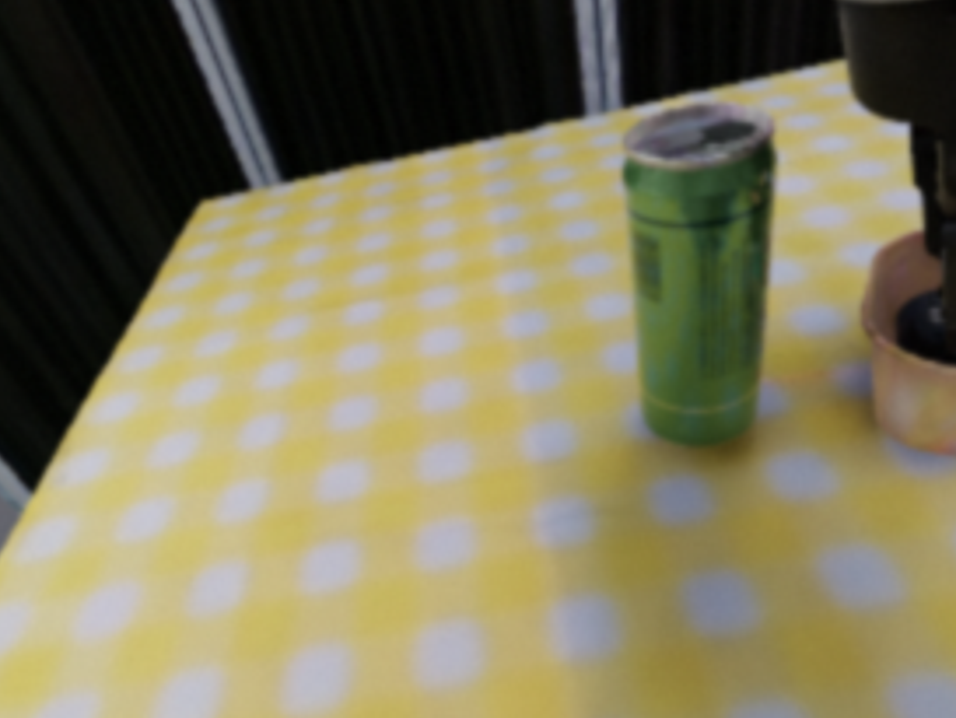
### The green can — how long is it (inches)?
5.9

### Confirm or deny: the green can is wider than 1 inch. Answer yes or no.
yes

